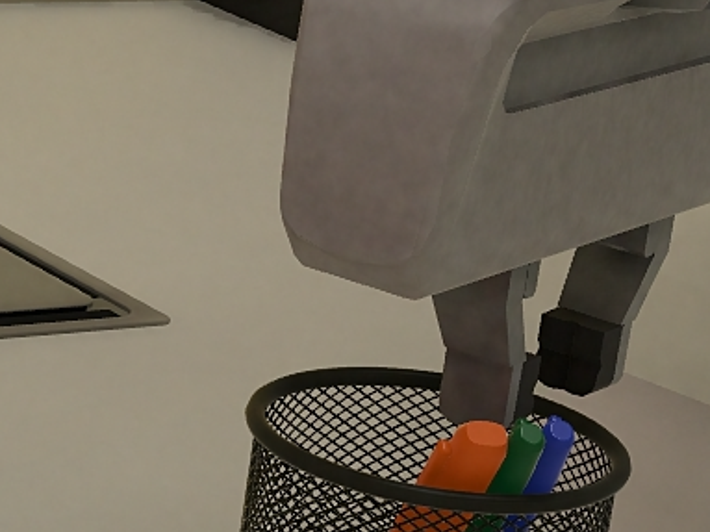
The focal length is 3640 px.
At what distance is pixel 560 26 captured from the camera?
79.4 centimetres

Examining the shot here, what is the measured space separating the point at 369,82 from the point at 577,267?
0.142 metres

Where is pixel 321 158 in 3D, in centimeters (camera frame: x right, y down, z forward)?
(-0.7, -2.3, 77.7)

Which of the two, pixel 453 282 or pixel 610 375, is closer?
pixel 453 282

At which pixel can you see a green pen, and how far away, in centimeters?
[519, 451], 79.2 centimeters

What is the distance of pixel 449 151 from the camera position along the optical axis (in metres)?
0.762

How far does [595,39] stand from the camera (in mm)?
819

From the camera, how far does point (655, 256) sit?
890mm

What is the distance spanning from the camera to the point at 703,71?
0.867m

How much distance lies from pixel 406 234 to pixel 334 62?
40 millimetres

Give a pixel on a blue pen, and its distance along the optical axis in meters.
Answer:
(560, 436), 0.794 meters

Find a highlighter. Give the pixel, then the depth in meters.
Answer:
(453, 456), 0.796 meters

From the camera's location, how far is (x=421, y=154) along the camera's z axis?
0.764 meters

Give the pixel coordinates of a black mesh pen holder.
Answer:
[618, 453]

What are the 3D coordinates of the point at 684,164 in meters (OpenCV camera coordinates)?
(0.079, -0.024, 0.871)

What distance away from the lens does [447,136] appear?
0.762 metres

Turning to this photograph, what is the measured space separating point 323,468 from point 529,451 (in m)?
0.047

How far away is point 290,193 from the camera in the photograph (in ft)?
2.566

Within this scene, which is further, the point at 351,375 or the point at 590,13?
the point at 351,375

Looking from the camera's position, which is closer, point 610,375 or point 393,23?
point 393,23

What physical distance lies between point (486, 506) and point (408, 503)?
1.7 centimetres
